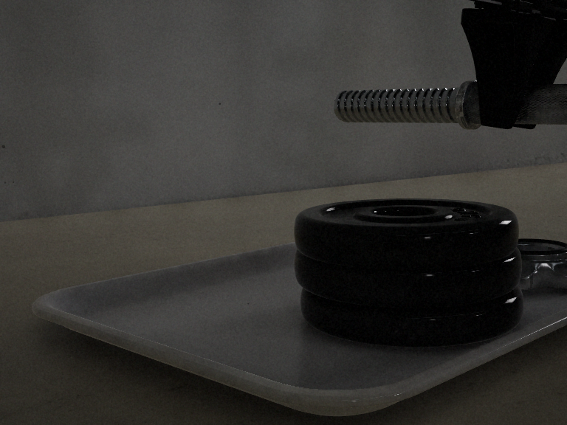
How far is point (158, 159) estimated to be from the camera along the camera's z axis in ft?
2.57

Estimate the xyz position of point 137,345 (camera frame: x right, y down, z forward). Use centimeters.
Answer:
(-5.1, 4.7, 27.4)

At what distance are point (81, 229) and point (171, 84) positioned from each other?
21.2 centimetres

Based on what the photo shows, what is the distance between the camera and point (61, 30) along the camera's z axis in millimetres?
717

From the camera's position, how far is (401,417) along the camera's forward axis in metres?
0.24

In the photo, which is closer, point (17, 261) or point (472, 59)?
point (17, 261)

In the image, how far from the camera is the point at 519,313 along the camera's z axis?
31.0cm

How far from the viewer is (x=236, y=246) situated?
540 mm

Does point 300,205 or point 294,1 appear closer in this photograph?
point 300,205

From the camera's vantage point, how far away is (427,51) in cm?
98.7

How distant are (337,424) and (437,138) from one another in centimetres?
81.2

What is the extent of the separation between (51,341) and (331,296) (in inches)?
4.72

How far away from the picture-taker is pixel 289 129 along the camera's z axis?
0.87 metres

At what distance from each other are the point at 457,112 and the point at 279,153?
0.37 meters

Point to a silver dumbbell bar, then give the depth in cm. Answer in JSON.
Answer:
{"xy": [440, 99], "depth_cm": 53.6}

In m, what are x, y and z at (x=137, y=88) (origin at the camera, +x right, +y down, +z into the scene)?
(-0.142, -0.121, 0.764)

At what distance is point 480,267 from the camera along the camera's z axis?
0.961 ft

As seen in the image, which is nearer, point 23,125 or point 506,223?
point 506,223

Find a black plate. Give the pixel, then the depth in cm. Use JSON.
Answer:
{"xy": [311, 279], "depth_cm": 31.1}

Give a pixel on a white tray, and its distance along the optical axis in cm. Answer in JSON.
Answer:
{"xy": [286, 357], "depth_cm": 28.5}
